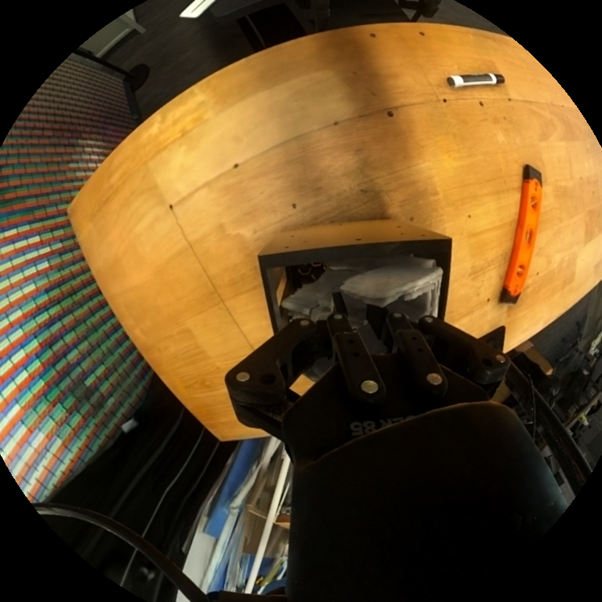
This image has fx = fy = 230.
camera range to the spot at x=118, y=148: 212 mm
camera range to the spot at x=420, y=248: 135 mm
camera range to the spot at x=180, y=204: 253 mm
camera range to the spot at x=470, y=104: 173 mm
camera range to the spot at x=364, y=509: 27 mm
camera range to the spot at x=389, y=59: 162 mm
